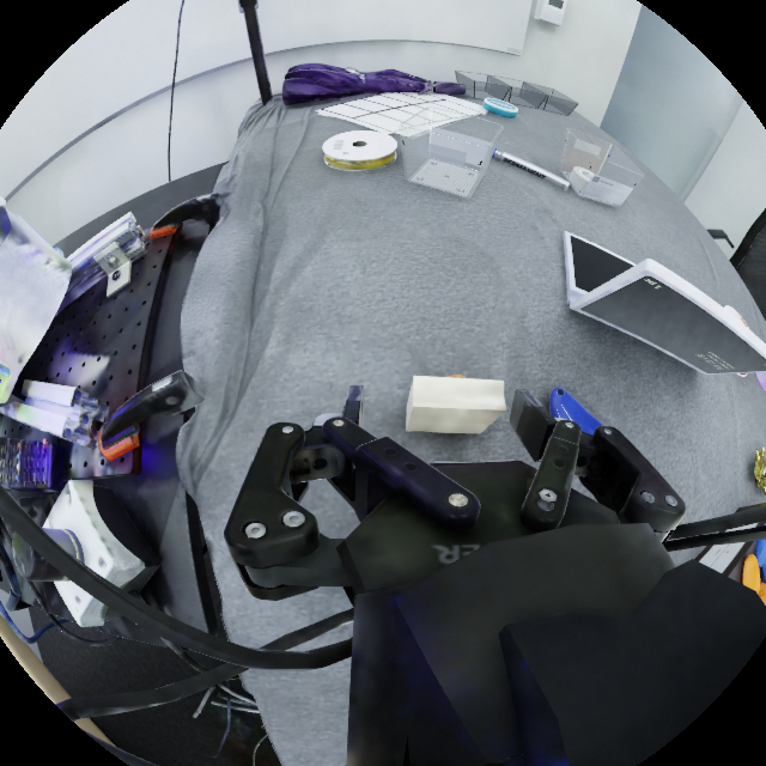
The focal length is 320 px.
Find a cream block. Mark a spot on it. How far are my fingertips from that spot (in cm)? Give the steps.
Where the fingertips would meet: pixel (438, 395), depth: about 17.3 cm
Cream block: pixel (457, 405), depth: about 16.2 cm
Ahead = object depth - fingertip depth = 16.2 - 17.3 = -1.1 cm
Right of the fingertips: about 0.8 cm
Down from the fingertips: about 0.5 cm
Distance = sqrt(ahead^2 + right^2 + down^2) = sqrt((-1.1)^2 + 0.8^2 + 0.5^2) = 1.4 cm
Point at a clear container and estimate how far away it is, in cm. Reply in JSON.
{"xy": [443, 141], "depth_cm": 25.0}
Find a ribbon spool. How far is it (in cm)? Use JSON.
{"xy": [344, 150], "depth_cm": 33.1}
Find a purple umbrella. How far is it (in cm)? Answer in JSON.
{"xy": [332, 83], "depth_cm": 43.1}
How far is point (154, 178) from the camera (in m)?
0.63
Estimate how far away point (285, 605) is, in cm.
15.9
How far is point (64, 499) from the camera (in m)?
0.13
